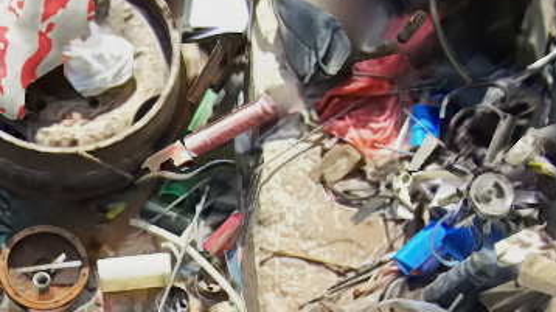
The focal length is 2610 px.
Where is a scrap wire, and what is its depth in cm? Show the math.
Pixel: (224, 286)
Edge pixels: (187, 245), (243, 307)
Apparent size = √((243 - 187)² + (307 - 245)²) = 84 px
Real size ≈ 14.7 cm
Distance = focal length × real size / apparent size = 2610 × 14.7 / 84 = 456.8 cm
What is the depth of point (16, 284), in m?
4.446
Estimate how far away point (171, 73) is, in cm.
451.0
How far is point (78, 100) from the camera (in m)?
4.531
